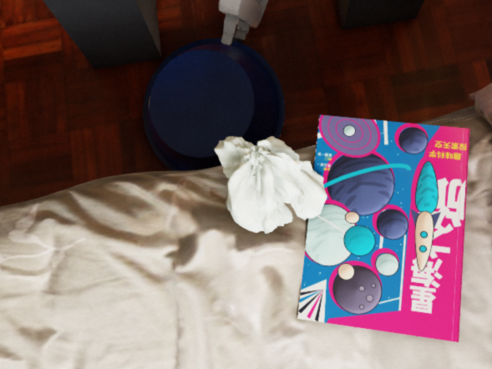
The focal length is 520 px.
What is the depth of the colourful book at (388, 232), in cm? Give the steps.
Real size ≈ 21.1 cm
Edge pixels: (378, 330), (400, 122)
Size in the image = sqrt((400 - 378)^2 + (330 - 122)^2) = 209 px
Depth = focal length * real size / size in the image = 520 * 21.1 / 209 = 52.5 cm
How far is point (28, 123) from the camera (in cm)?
104.4
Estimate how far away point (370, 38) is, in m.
1.000
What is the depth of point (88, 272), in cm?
54.8
